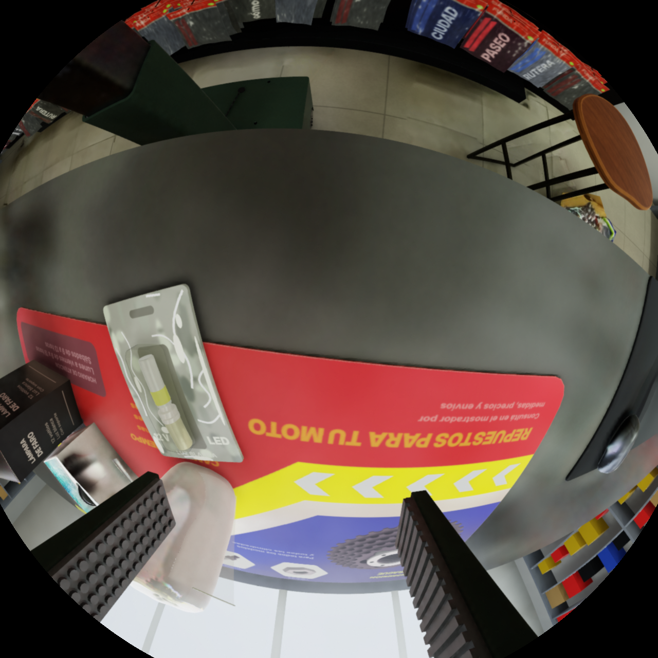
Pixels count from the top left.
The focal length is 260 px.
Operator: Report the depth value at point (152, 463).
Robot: That's 0.180 meters.
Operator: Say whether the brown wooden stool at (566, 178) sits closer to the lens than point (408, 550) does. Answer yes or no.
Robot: No
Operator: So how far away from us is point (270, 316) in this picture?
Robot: Somewhere near 0.140 meters.
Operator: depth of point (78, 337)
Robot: It's 0.144 meters away.
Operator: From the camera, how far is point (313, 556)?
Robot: Estimated at 0.224 meters.
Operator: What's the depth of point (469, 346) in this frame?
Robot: Its depth is about 0.144 meters.
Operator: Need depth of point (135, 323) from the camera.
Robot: Point (135, 323) sits about 0.136 meters away.
